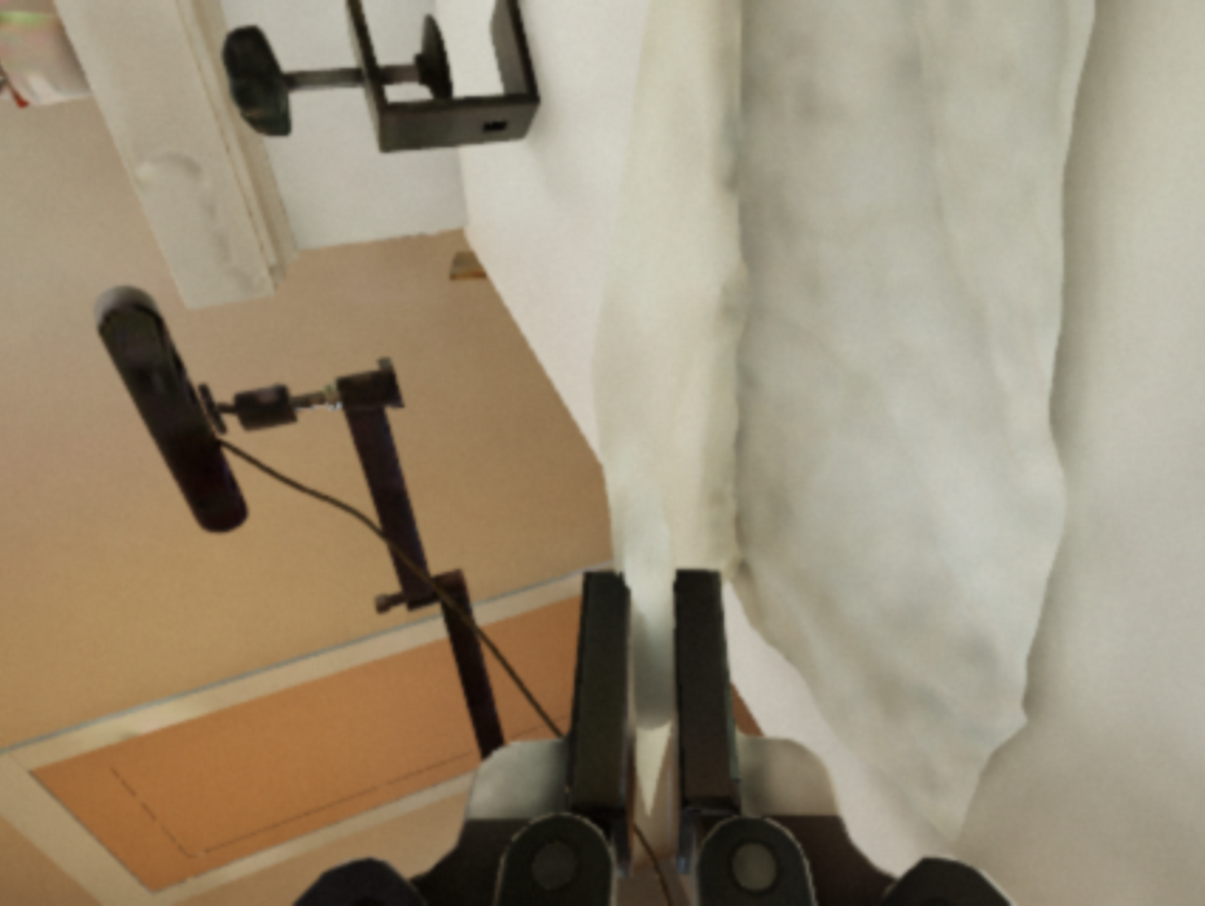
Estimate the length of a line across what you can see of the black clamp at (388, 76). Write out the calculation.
True size ≈ 12.6 cm
Edges: (226, 76), (534, 76)
Size in the image = 534 - 226 = 308 px
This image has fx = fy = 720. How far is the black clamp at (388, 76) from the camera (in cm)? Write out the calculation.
Distance from the camera = focal length · true size / size in the image = 720 · 12.6 / 308 = 29.5 cm
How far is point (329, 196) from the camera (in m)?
0.545
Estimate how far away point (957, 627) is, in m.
0.137
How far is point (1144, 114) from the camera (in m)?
0.091
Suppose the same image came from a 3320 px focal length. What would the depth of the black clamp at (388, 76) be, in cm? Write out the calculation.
Distance from the camera = focal length · true size / size in the image = 3320 · 12.6 / 308 = 135.8 cm
